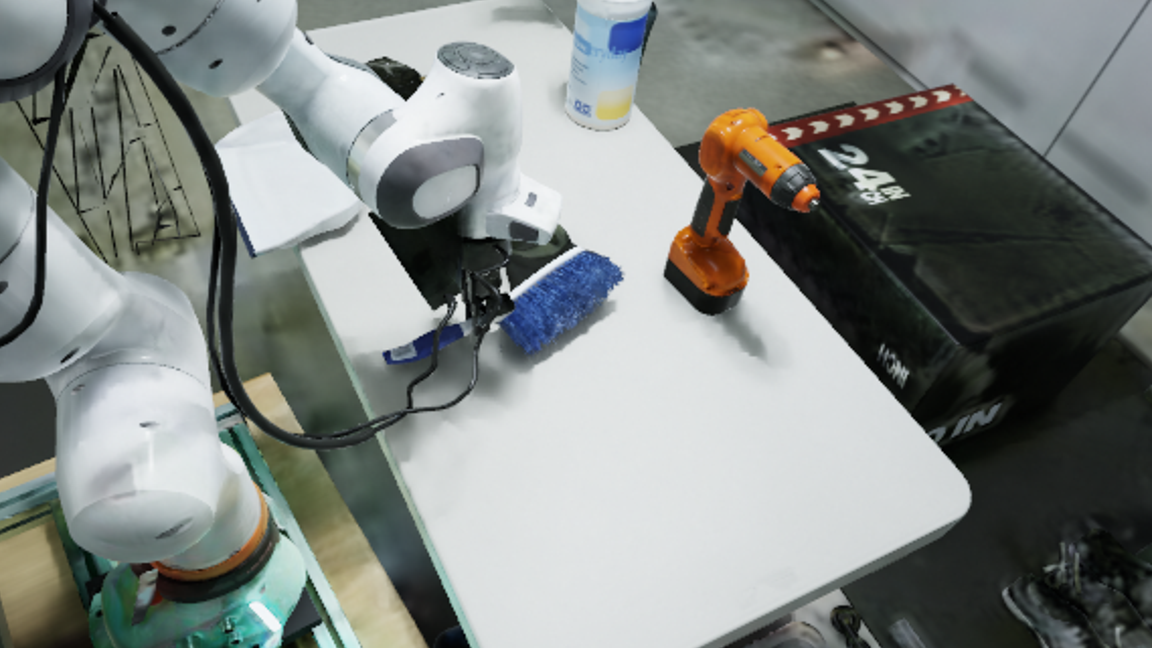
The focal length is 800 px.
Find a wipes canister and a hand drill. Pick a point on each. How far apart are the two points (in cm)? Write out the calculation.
Wipes canister: pixel (602, 88), depth ~ 122.8 cm
Hand drill: pixel (770, 169), depth ~ 88.0 cm
Gap in the image plane ~ 28.6 cm
Depth gap = 122.8 - 88.0 = 34.8 cm
Total distance = sqrt(gap in the image plane**2 + depth gap**2) = sqrt(28.6**2 + 34.8**2) = 45.0 cm
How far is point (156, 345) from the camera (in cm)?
60.7
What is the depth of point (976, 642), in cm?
176.2
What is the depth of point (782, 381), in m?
1.023
